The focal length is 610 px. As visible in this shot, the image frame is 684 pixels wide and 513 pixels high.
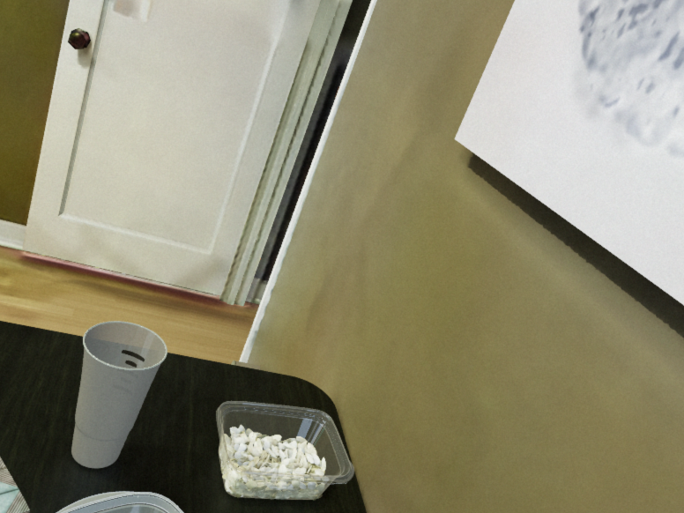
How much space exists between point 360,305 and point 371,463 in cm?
30.2

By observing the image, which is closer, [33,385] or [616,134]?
[616,134]

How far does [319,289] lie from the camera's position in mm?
1385

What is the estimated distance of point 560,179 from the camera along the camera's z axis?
1.993 ft

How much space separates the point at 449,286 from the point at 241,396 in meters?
0.41

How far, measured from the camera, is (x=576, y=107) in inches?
24.04

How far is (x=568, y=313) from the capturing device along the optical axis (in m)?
0.60

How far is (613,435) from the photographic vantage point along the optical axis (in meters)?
0.51

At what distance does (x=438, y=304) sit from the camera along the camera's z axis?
0.85 metres

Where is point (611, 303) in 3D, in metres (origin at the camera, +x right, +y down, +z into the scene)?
(0.243, 0.042, 0.547)

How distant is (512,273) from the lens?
0.70 m

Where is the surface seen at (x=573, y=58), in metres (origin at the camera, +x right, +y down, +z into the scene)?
(0.241, -0.206, 0.636)

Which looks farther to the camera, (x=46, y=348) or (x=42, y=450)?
(x=46, y=348)

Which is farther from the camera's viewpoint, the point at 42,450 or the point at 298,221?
the point at 298,221

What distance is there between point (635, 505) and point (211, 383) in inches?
27.84

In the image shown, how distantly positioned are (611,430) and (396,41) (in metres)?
1.00

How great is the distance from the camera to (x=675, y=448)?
17.76 inches
